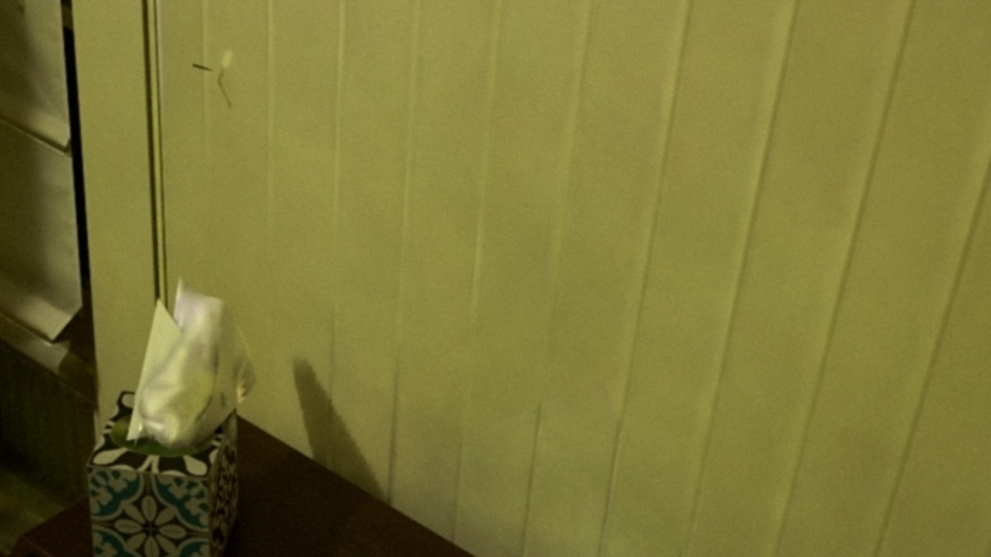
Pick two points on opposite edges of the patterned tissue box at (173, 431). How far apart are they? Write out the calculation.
Real size ≈ 11.6 cm
Edge pixels: (106, 422), (236, 440)
Apparent size = √((236 − 106)² + (440 − 422)²) = 131 px
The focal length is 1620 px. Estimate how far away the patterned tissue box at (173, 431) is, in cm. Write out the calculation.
Depth = focal length × real size ÷ apparent size = 1620 × 11.6 ÷ 131 = 143.5 cm
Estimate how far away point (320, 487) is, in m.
1.614
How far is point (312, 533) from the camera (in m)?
1.559
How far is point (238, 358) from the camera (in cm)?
150.6
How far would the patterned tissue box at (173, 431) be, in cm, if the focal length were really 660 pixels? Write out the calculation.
Depth = focal length × real size ÷ apparent size = 660 × 11.6 ÷ 131 = 58.4 cm
